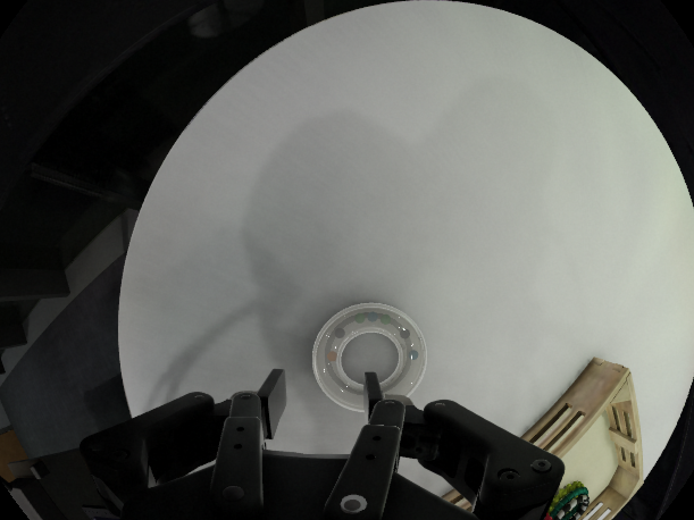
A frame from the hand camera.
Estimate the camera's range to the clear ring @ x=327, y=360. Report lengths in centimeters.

Approx. 18.5 cm.

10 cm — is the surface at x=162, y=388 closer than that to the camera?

Nope.

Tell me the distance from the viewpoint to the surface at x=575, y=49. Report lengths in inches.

Approx. 9.0 in.

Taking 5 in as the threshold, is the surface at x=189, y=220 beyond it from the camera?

Yep.

